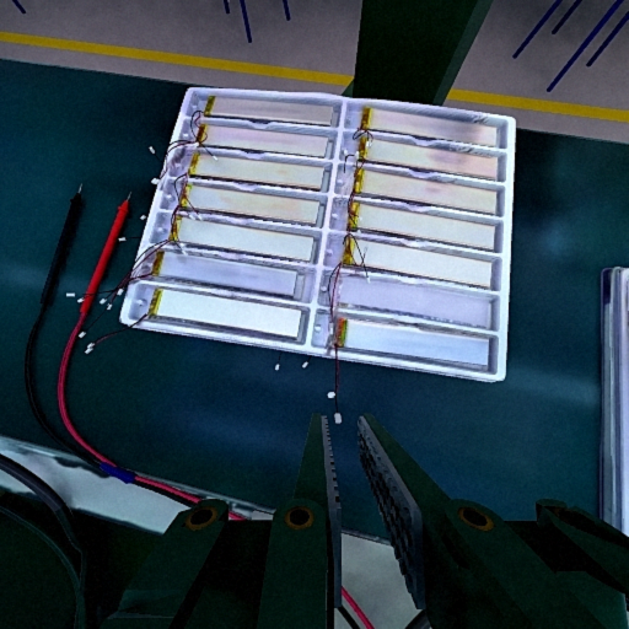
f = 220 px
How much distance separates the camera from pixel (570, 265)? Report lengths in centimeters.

Roughly 20.4 centimeters.

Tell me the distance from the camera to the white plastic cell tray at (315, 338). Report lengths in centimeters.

Roughly 18.8 centimeters.

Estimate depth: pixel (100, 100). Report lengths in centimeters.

Roughly 25.3 centimeters.

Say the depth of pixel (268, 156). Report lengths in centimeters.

Roughly 20.8 centimeters.

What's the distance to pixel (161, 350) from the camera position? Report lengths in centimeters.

Roughly 20.9 centimeters.

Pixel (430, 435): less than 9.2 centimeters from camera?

No.

